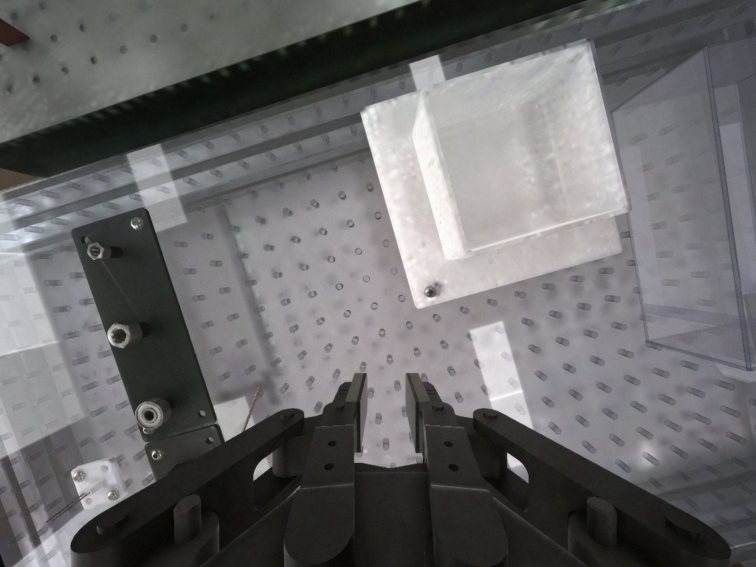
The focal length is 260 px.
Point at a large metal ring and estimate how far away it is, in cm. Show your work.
Pixel: (145, 412)
Endpoints: (146, 400), (160, 425)
Span in the image = sqrt((160 - 146)**2 + (425 - 400)**2) = 29 px
Real span ~ 2.4 cm
Distance = focal length * real span / span in the image = 260 * 2.4 / 29 = 21.5 cm
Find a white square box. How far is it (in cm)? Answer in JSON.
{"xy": [493, 185], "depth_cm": 21.0}
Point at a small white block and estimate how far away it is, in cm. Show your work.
Pixel: (98, 483)
Endpoints: (92, 462), (106, 504)
Span in the image = sqrt((106 - 92)**2 + (504 - 462)**2) = 44 px
Real span ~ 4.1 cm
Distance = focal length * real span / span in the image = 260 * 4.1 / 44 = 24.2 cm
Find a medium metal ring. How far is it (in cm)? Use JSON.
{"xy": [122, 342], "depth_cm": 20.6}
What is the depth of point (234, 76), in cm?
20.6
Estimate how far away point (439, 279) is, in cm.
21.7
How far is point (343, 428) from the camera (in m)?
0.08
